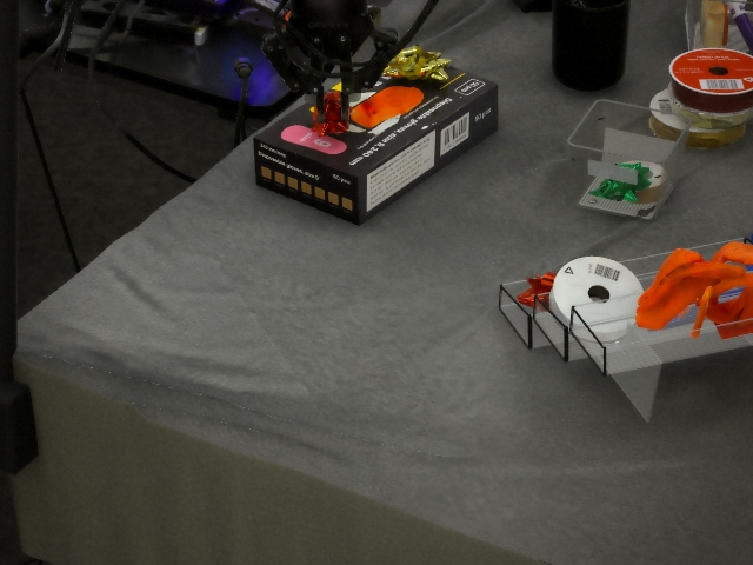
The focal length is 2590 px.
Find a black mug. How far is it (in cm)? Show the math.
Pixel: (578, 59)
Endpoints: (551, 44), (626, 46)
Size in the image = √((626 − 551)² + (46 − 44)²) = 75 px
Actual size ≈ 7.9 cm
Distance from the camera = focal length × actual size / size in the image = 2590 × 7.9 / 75 = 272.8 cm
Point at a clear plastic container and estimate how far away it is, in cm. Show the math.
Pixel: (595, 153)
Endpoints: (611, 214), (635, 104)
Size in the image = √((635 − 611)² + (214 − 104)²) = 113 px
Actual size ≈ 11.8 cm
Distance from the camera = focal length × actual size / size in the image = 2590 × 11.8 / 113 = 270.5 cm
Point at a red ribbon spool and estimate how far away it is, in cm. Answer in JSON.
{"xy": [725, 85], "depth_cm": 263.0}
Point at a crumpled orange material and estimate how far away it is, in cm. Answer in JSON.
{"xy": [673, 290], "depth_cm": 223.6}
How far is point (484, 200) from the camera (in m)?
2.571
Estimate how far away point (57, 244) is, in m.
3.871
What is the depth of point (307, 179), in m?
2.550
